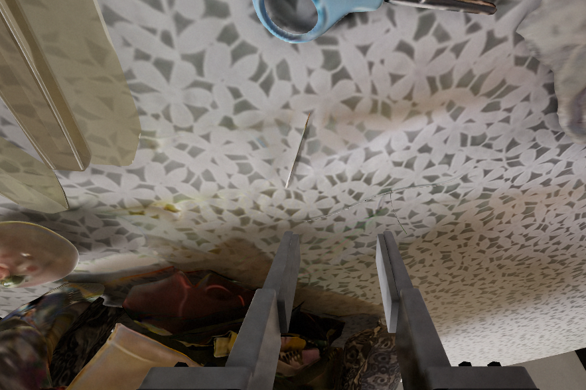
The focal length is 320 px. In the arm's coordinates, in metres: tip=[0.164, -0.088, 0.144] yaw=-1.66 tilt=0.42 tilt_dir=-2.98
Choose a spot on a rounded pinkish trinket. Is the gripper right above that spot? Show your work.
Rounded pinkish trinket: at (24, 253)
Spot straight below the gripper: (329, 177)
Gap right in the image ≈ -0.181 m
Gap up in the image ≈ -0.018 m
Image right, in the arm's axes = (cos(yaw), sin(yaw)) = (cos(-1.66), sin(-1.66)) = (-0.089, -0.996)
Image up, in the arm's axes = (-sin(yaw), cos(yaw)) = (0.996, -0.089)
Move = gap right × image right + gap up × image up = -0.181 × (-0.089, -0.996) + (-0.018) × (0.996, -0.089) = (-0.002, 0.182) m
Target = tip + move = (0.164, -0.088) + (-0.002, 0.182) = (0.162, 0.094) m
Distance to move = √((-0.002)² + 0.182²) = 0.182 m
Lined up (within 0.02 m)? 0.182 ≥ 0.02, so no
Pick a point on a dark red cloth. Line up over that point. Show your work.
Dark red cloth: at (151, 302)
Spot straight below the gripper: (329, 177)
Gap right in the image ≈ -0.144 m
Gap up in the image ≈ -0.097 m
Image right, in the arm's axes = (cos(yaw), sin(yaw)) = (cos(-1.66), sin(-1.66)) = (-0.089, -0.996)
Image up, in the arm's axes = (-sin(yaw), cos(yaw)) = (0.996, -0.089)
Move = gap right × image right + gap up × image up = -0.144 × (-0.089, -0.996) + (-0.097) × (0.996, -0.089) = (-0.084, 0.152) m
Target = tip + move = (0.164, -0.088) + (-0.084, 0.152) = (0.080, 0.064) m
Distance to move = √((-0.084)² + 0.152²) = 0.174 m
Lined up to begin with (within 0.02 m)? 0.174 ≥ 0.02, so no
